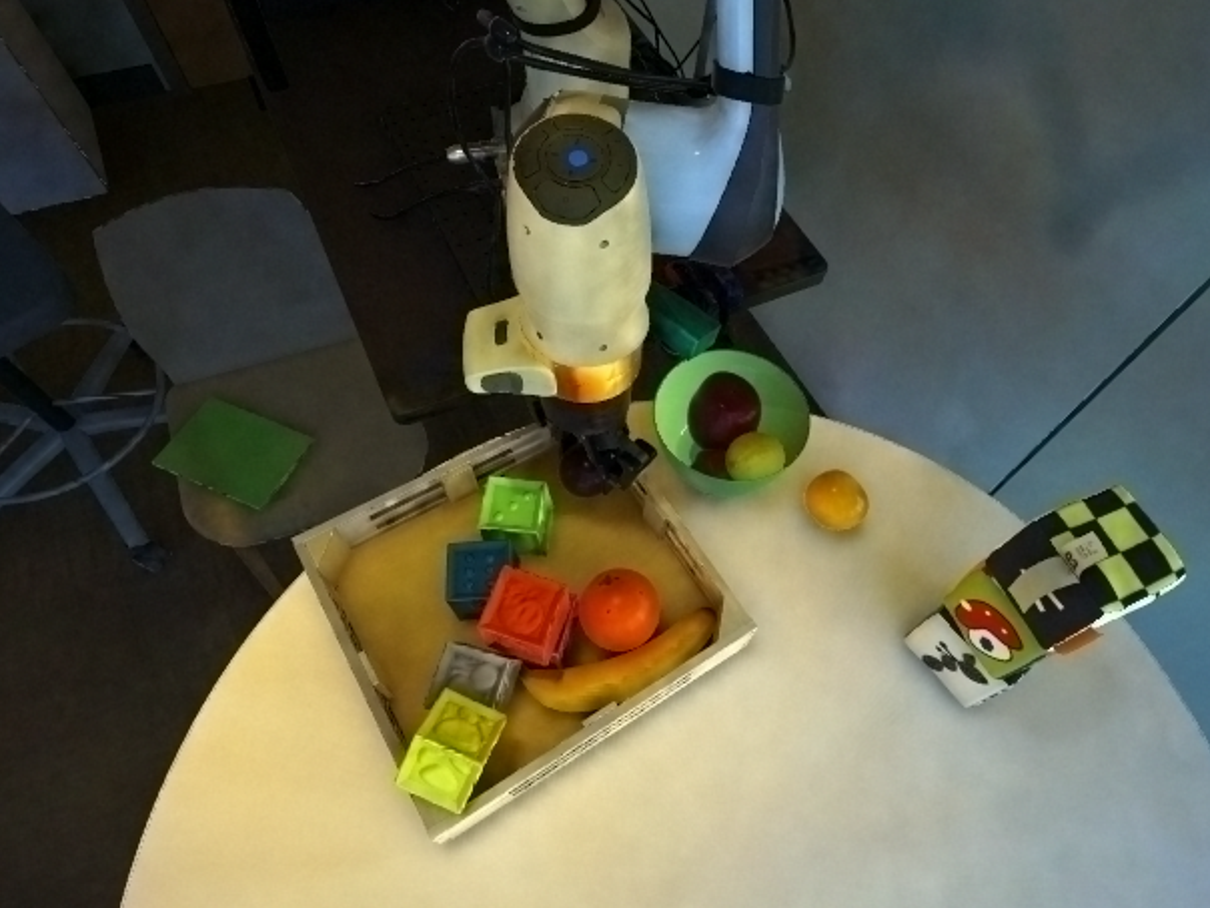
Seen from the camera, the red block at (535, 628) lies at a depth of 0.55 metres.
Measured across, the yellow green block at (435, 774) comes to 0.05 metres.
Physically, the block at (1114, 552) is about 0.11 metres in length.
Between the yellow green block at (435, 774) and the swivel chair at (1, 269), the nearer to the camera turns out to be the yellow green block.
